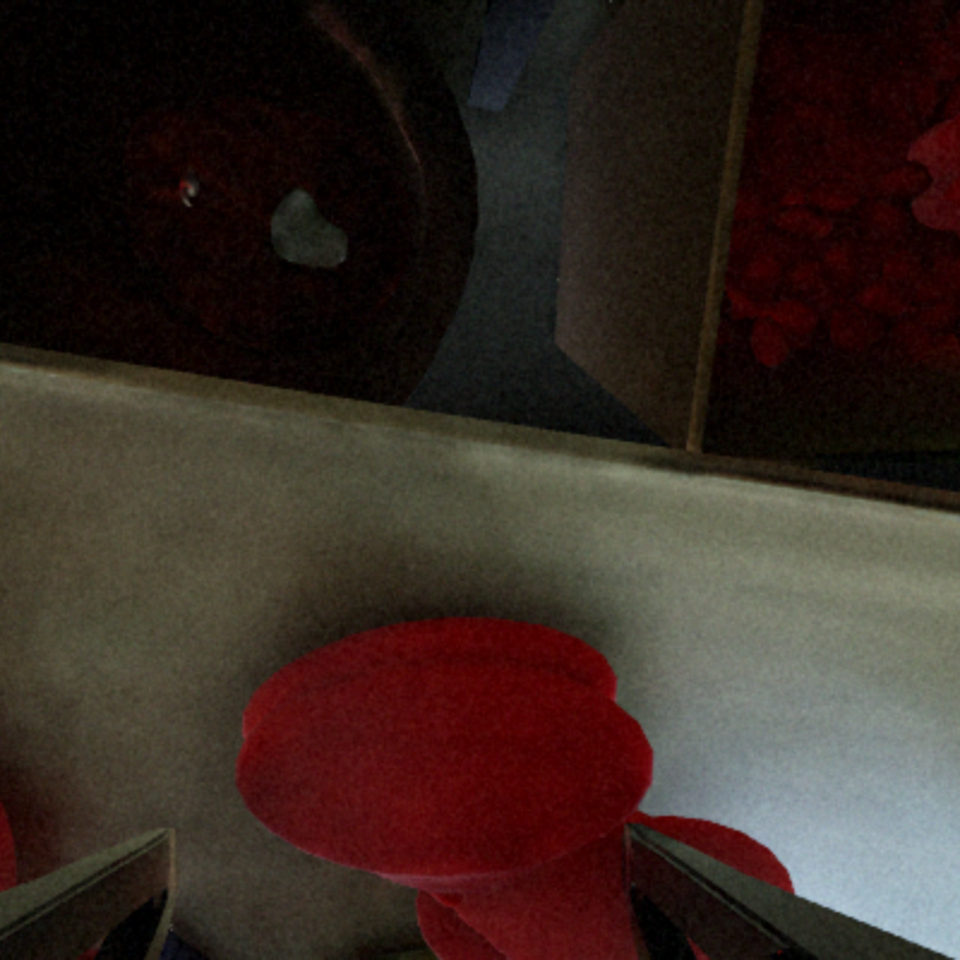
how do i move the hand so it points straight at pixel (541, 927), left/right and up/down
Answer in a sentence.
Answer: Lining up the fingers on pixel (541, 927) means moving them 30 millimetres right and 20 millimetres down.
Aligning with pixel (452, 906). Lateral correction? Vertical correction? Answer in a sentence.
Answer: The gripper is lined up with pixel (452, 906) once it moves 11 millimetres right and 24 millimetres down.
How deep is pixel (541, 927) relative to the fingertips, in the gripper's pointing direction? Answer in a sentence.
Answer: Looking down the gripper's axis, the fingertips are behind pixel (541, 927) by 8 millimetres.
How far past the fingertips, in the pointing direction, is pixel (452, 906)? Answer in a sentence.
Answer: Ignoring sideways offset, pixel (452, 906) is ahead of the fingertips along the gripper's axis by 19 millimetres.
